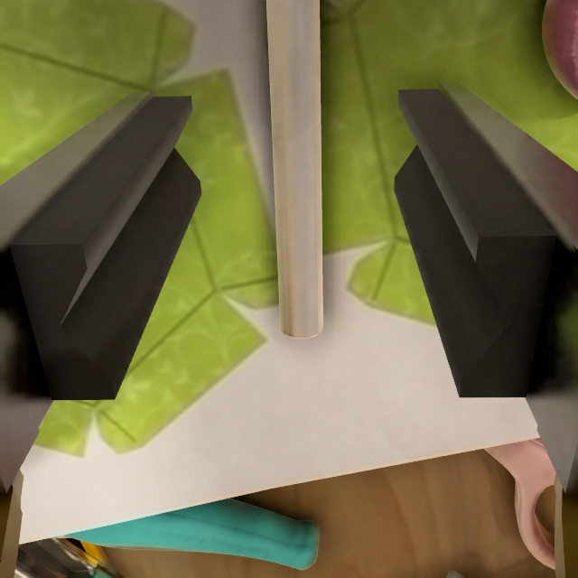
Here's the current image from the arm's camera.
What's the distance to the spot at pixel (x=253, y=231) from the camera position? About 0.163 metres.
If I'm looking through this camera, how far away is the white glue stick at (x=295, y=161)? Roughly 0.141 metres from the viewpoint.
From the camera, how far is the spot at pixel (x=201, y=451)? Maybe 0.191 metres.
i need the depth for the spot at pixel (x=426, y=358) Roughly 0.172 metres from the viewpoint.
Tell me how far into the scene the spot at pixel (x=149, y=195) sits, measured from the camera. 0.107 metres.
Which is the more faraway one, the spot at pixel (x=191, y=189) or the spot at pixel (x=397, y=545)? It's the spot at pixel (x=397, y=545).
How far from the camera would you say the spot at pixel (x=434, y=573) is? It's roughly 0.241 metres from the lens.
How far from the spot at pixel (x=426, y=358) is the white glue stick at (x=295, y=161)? Straight line: 0.067 metres.
